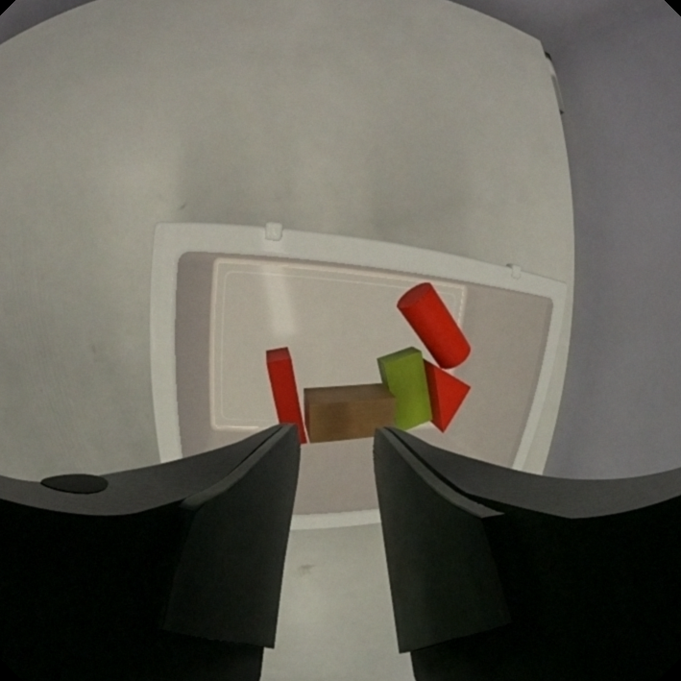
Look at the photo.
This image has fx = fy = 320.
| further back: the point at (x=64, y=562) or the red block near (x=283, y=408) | The red block near (x=283, y=408). |
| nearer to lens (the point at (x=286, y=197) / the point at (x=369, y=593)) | The point at (x=286, y=197). |
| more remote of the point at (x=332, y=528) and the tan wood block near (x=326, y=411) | The point at (x=332, y=528). |
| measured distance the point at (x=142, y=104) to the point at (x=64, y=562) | 22.3 centimetres. |
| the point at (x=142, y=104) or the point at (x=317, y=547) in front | The point at (x=142, y=104). |
